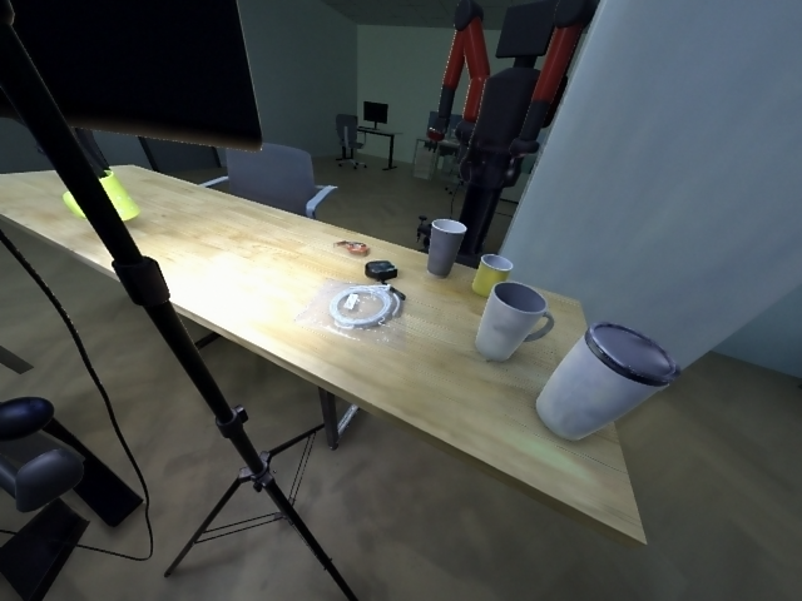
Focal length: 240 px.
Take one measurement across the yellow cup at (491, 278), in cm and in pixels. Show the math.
Physical size ≈ 11.3 cm
Edges: (485, 297), (499, 255)
Size in pixels = √((499 - 485)² + (297 - 255)²) = 44 px
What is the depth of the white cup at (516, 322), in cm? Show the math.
Physical size ≈ 13.8 cm
Edges: (504, 360), (529, 286)
Size in pixels = √((529 - 504)² + (360 - 286)²) = 78 px
Distance from the camera = focal length · physical size / size in pixels = 240 · 13.8 / 78 = 42.5 cm
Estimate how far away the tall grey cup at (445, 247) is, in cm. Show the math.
Physical size ≈ 15.2 cm
Edges: (440, 279), (450, 220)
Size in pixels = √((450 - 440)² + (279 - 220)²) = 60 px
Distance from the camera = focal length · physical size / size in pixels = 240 · 15.2 / 60 = 60.8 cm
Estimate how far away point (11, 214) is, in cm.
65.3
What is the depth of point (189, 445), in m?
0.874
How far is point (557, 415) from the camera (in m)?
0.325
